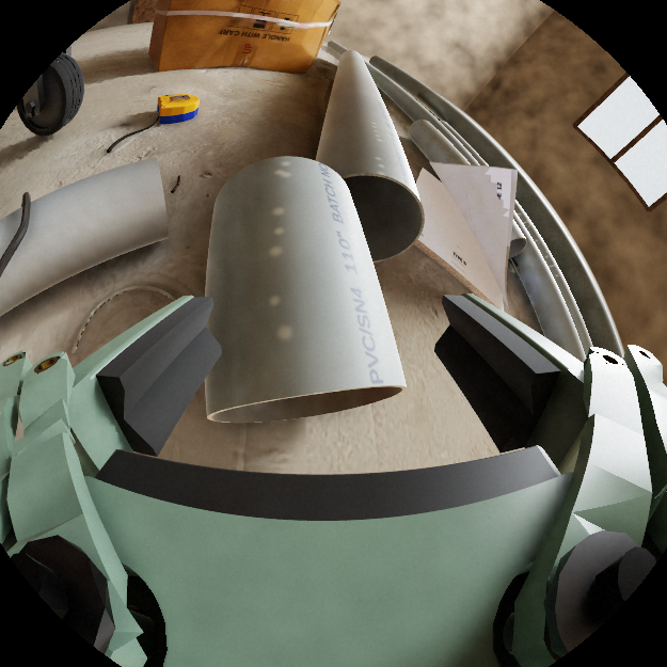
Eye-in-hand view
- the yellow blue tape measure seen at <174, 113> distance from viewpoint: 27.0 cm
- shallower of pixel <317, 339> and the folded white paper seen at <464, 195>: pixel <317, 339>
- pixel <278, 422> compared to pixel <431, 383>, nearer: pixel <278, 422>
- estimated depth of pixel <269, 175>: 14.4 cm
